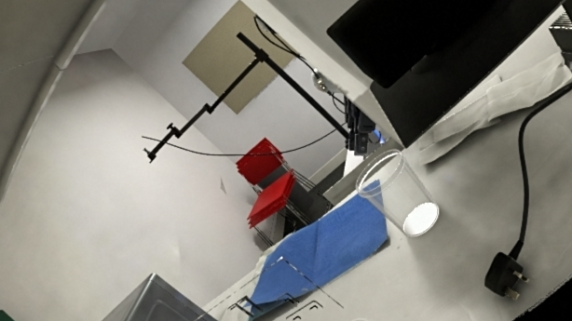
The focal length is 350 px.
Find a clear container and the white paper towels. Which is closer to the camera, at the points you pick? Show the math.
Clear container: at (408, 216), depth: about 54.1 cm
White paper towels: at (427, 147), depth: about 74.0 cm
Comparison: 54.1 < 74.0
Closer: clear container
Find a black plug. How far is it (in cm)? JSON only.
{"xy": [495, 277], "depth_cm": 33.0}
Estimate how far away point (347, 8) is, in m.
0.33
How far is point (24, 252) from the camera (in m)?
1.37
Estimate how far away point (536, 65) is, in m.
0.58
